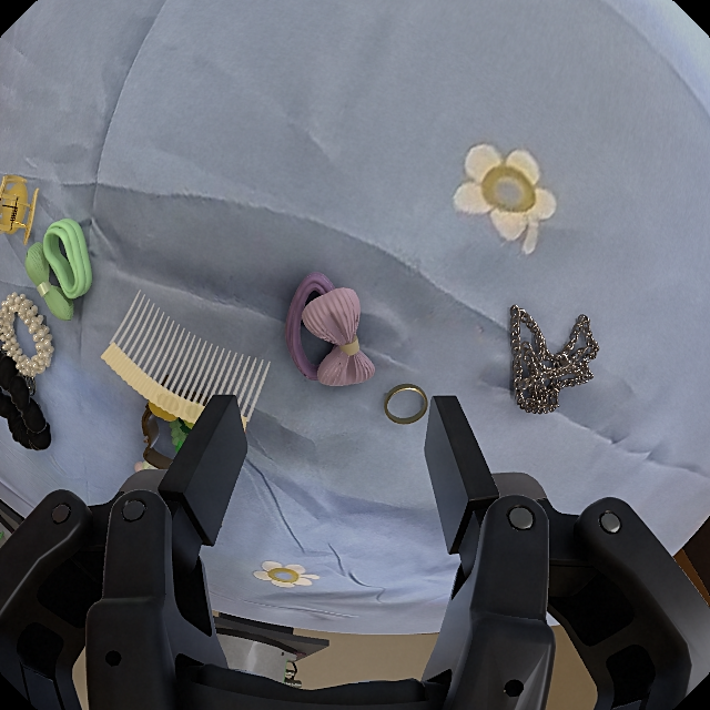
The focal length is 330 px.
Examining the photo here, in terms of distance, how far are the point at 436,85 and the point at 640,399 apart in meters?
0.240

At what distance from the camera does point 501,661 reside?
0.074 ft

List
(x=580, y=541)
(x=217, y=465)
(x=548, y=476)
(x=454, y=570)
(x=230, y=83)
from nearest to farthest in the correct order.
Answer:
(x=580, y=541) → (x=217, y=465) → (x=230, y=83) → (x=548, y=476) → (x=454, y=570)

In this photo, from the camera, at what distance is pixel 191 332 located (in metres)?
0.149

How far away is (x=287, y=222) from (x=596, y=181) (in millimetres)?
150

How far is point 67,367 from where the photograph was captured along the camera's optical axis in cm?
15.4

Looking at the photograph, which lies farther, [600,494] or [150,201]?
[600,494]

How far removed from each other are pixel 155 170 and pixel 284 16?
88mm

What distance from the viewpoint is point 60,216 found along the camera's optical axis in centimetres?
11.8

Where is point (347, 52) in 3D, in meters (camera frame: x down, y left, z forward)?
(-0.123, 0.003, 0.094)

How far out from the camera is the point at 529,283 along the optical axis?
0.459ft

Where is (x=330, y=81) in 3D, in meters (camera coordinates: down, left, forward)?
(-0.110, 0.010, 0.099)

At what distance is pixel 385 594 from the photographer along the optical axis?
242 mm

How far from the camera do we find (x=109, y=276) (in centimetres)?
13.5

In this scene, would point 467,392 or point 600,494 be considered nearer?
point 467,392

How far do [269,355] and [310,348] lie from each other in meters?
0.021

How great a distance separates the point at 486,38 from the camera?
0.089 meters
